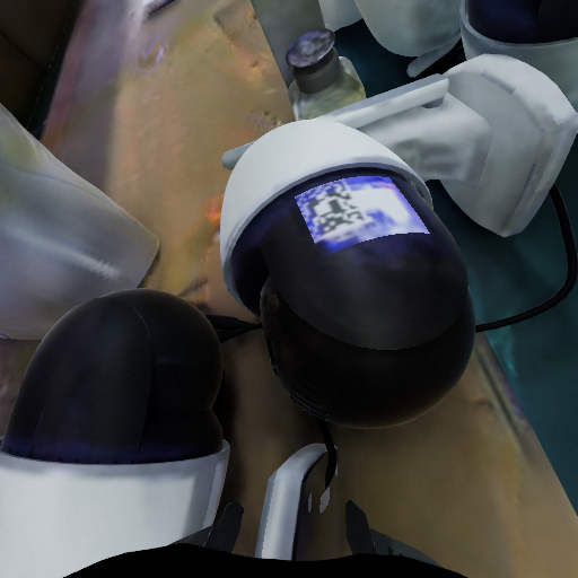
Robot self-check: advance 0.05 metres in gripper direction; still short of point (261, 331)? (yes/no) yes
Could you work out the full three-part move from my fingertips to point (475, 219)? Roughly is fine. right 0.12 metres, up 0.13 metres, forward 0.07 metres
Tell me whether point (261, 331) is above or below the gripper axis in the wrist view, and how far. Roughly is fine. up 0.06 metres
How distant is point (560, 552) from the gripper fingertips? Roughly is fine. 0.12 metres
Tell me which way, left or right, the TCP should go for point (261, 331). left
